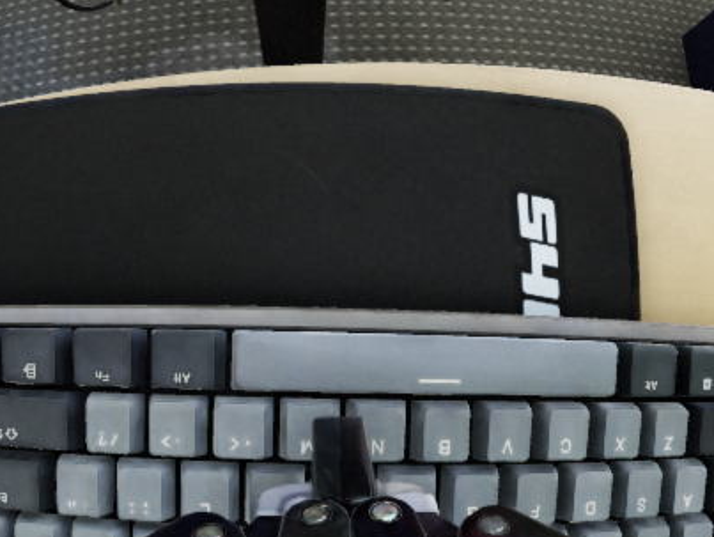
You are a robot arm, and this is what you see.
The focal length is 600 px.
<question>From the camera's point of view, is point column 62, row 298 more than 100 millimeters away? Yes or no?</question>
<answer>Yes.</answer>
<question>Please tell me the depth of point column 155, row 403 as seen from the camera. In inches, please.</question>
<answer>~6.1 inches.</answer>
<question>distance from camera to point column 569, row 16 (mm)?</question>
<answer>~1076 millimeters.</answer>
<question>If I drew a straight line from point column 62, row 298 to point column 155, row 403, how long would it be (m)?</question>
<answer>~0.059 meters.</answer>
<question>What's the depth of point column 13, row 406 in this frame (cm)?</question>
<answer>~15.1 centimeters.</answer>
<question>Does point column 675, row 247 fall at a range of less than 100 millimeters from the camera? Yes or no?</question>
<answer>No.</answer>
